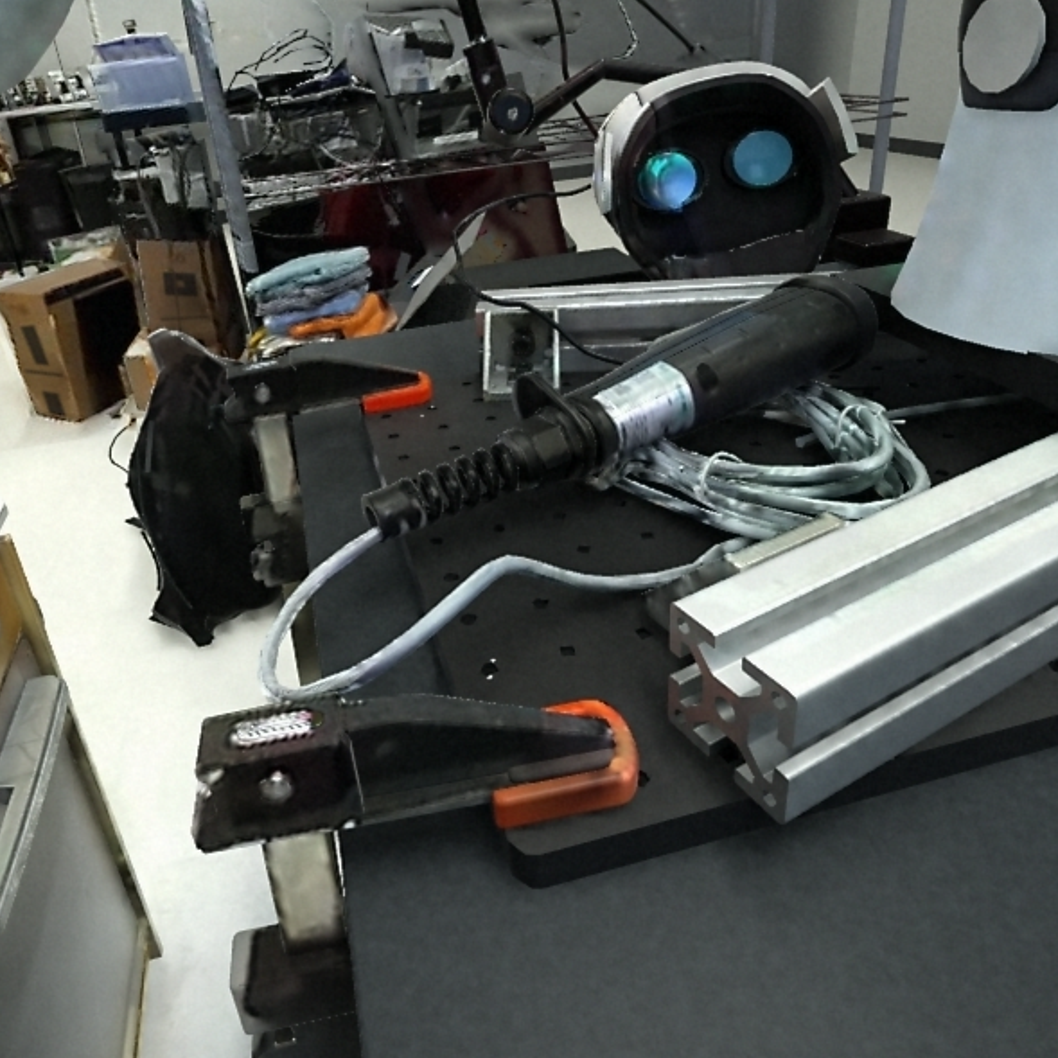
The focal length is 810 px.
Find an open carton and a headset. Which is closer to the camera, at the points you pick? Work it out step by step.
Open carton: at (67, 340), depth ~ 233.5 cm
Headset: at (688, 209), depth ~ 55.0 cm
Depths: 55.0 < 233.5
Answer: headset
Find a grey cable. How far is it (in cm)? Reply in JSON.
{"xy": [852, 442], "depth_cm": 31.5}
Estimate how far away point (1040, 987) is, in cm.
16.6
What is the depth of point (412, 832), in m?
0.213
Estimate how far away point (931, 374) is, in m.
0.409
